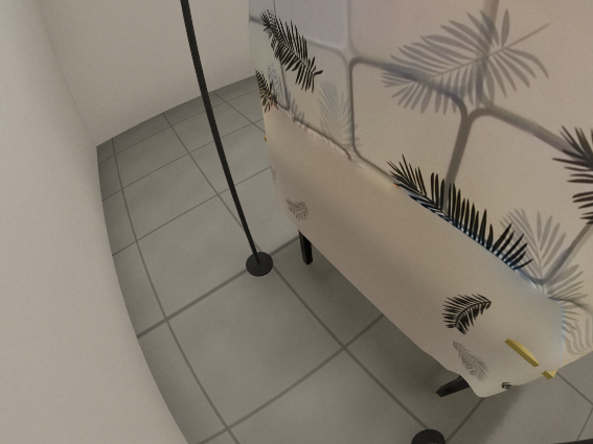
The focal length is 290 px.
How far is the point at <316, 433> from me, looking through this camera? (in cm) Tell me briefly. Somewhere near 94.2 centimeters.
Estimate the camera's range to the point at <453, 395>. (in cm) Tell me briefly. The depth is 94.6 centimeters.
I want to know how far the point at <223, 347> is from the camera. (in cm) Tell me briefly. 121.0 centimeters.
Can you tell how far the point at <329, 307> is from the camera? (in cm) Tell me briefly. That's 129.1 centimeters.
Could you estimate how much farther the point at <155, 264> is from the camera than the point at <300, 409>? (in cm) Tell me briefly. The point at <155, 264> is farther by 51.1 centimeters.
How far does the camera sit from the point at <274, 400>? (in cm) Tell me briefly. Roughly 104.4 centimeters from the viewpoint.
